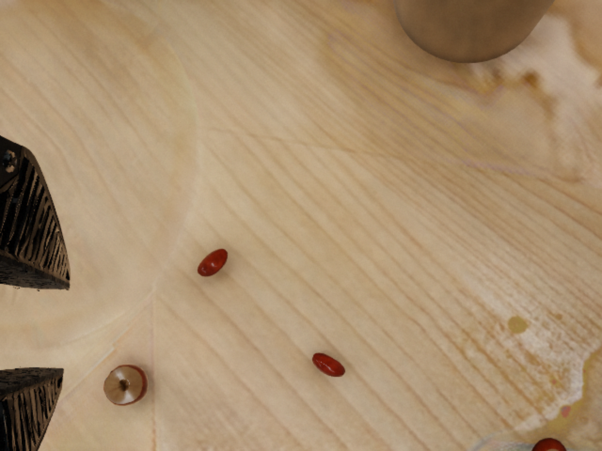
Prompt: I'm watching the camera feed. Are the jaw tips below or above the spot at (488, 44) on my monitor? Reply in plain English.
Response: The jaw tips appear below the spot at (488, 44) in the picture.

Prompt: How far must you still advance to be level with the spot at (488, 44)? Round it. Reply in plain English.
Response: About 3 cm, forward only.

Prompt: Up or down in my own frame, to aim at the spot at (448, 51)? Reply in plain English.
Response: Should be up.

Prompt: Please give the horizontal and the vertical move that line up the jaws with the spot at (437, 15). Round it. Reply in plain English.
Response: That's 11 cm right and 9 cm up.

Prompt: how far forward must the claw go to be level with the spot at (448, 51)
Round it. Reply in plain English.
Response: Looks like 4 cm.

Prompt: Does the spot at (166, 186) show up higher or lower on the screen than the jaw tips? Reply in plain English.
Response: In the camera image, the spot at (166, 186) appears higher than the jaw tips.

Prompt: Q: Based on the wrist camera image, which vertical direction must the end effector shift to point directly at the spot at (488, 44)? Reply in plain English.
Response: Looks like up.

